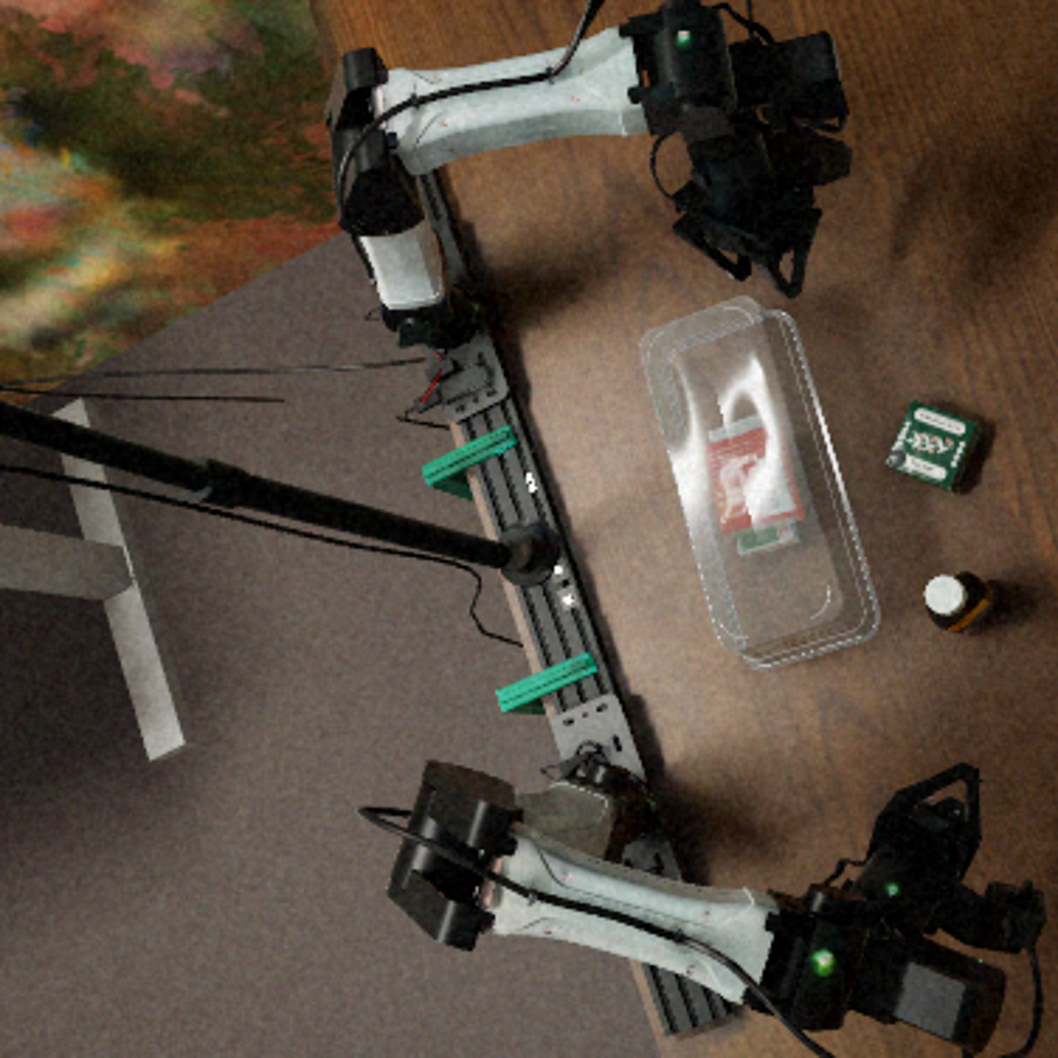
In reality, the dark green small box at (x=927, y=457) is 0.07 metres wide.
Based on the photo, the length of the clear plastic container at (x=730, y=378) is estimated at 0.32 metres.
The dark green small box at (x=927, y=457) lies at roughly 1.37 metres from the camera.
